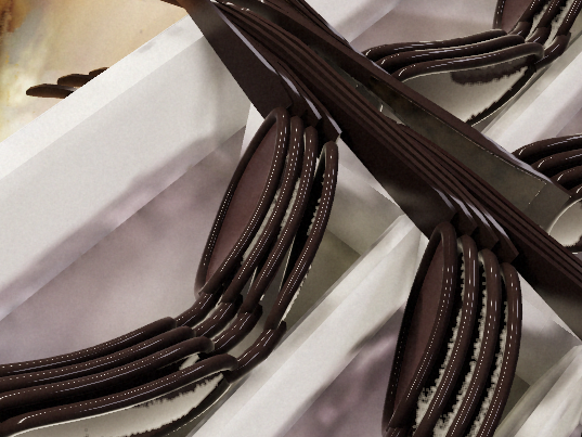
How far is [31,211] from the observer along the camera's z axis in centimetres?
29.5

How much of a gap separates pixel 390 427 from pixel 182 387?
55mm

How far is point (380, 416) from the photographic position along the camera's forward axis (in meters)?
0.298

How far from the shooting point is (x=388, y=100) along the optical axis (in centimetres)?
30.6

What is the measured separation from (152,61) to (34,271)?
0.074m

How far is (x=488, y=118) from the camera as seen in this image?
1.227 feet

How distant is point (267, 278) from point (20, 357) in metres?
0.084

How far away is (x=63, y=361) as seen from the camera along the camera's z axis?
251mm

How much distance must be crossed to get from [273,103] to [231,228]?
0.141ft

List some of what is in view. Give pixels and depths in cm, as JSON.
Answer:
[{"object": "sunglasses", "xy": [149, 415], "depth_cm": 25.6}]

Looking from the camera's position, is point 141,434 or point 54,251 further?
point 54,251

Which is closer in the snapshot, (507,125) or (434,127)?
(434,127)

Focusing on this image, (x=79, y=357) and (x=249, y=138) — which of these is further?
(x=249, y=138)

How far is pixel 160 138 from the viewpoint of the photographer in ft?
1.070

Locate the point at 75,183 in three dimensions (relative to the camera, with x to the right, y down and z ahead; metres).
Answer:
(-0.065, -0.010, 0.304)

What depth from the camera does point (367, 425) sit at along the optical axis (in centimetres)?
29.6

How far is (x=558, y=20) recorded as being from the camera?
0.388 meters

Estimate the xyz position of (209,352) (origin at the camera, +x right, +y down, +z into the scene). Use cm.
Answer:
(-2.2, 3.6, 26.8)
